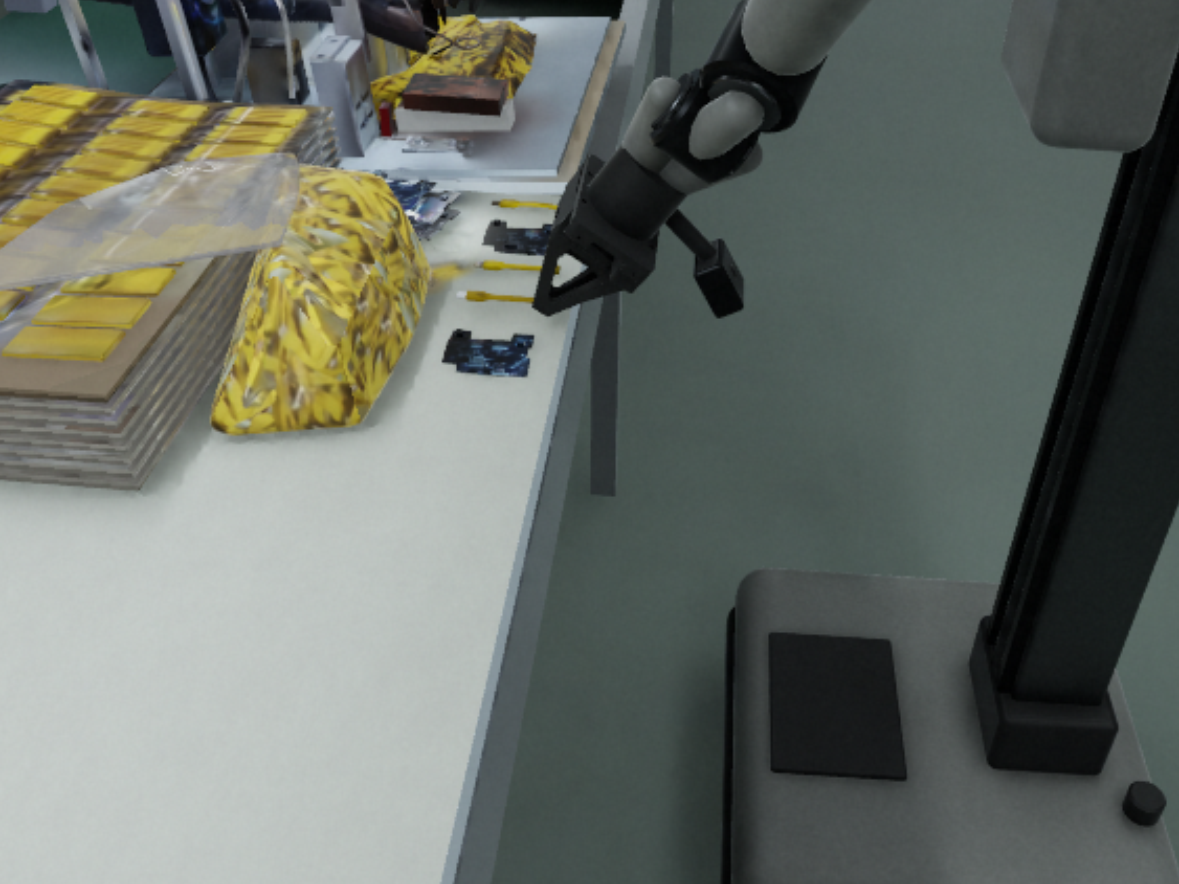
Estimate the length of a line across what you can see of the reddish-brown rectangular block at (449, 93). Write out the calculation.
Real span ≈ 9.1 cm
Edge pixels: (404, 90), (506, 98)
Span in pixels = √((506 − 404)² + (98 − 90)²) = 102 px
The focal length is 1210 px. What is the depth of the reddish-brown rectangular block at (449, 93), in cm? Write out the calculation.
Depth = focal length × real span / span in pixels = 1210 × 9.1 / 102 = 108.0 cm
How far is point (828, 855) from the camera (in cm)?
124.2
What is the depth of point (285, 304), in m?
0.753
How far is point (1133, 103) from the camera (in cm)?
87.5
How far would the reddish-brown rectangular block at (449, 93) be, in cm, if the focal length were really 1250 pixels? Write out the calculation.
Depth = focal length × real span / span in pixels = 1250 × 9.1 / 102 = 111.5 cm
